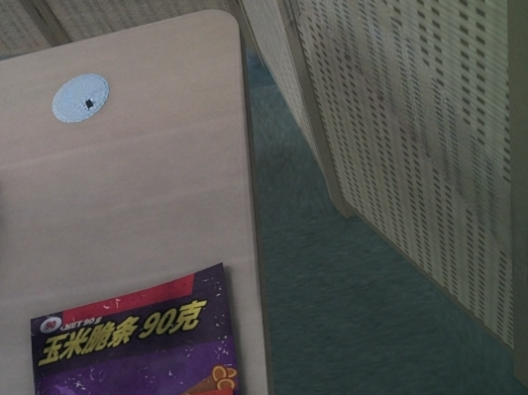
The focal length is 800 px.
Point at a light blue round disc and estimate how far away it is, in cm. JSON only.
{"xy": [93, 95], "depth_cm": 95.6}
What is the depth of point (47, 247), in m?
0.85
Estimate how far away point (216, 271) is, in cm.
76.5
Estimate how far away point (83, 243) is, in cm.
84.1
